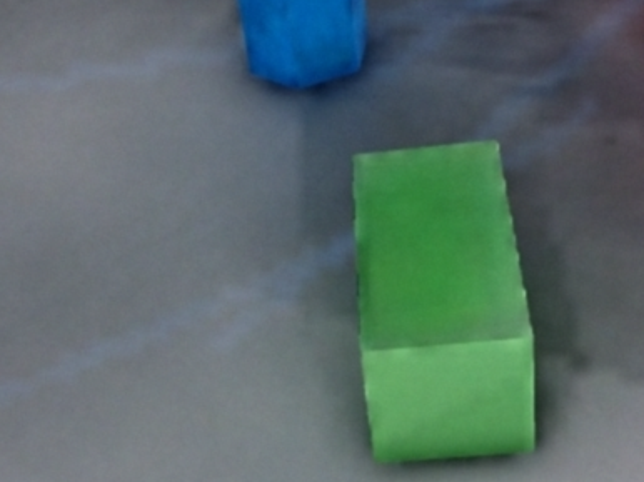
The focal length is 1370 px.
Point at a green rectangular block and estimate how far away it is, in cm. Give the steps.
Pixel: (412, 319)
Endpoints: (359, 311), (525, 294)
Size in the image = sqrt((525 - 359)^2 + (311 - 294)^2) = 167 px
Physical size ≈ 2.9 cm
Distance = focal length * physical size / size in the image = 1370 * 2.9 / 167 = 23.8 cm
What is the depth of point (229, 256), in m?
0.31
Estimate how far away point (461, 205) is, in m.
0.26
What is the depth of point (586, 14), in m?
0.36
